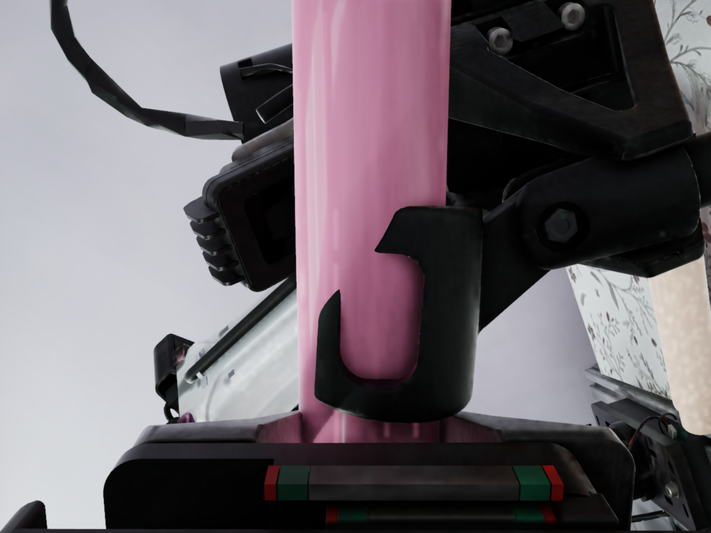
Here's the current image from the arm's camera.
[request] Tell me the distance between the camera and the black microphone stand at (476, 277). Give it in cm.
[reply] 15.7 centimeters.
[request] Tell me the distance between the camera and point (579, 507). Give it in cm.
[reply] 9.6 centimeters.
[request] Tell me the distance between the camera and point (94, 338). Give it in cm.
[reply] 88.9 centimeters.
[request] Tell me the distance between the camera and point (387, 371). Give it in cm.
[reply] 15.6 centimeters.
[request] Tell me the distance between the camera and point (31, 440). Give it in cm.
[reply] 89.2 centimeters.
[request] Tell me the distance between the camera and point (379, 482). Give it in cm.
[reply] 9.6 centimeters.
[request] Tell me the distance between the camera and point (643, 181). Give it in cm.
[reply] 15.3 centimeters.
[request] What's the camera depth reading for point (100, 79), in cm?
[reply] 23.3 centimeters.
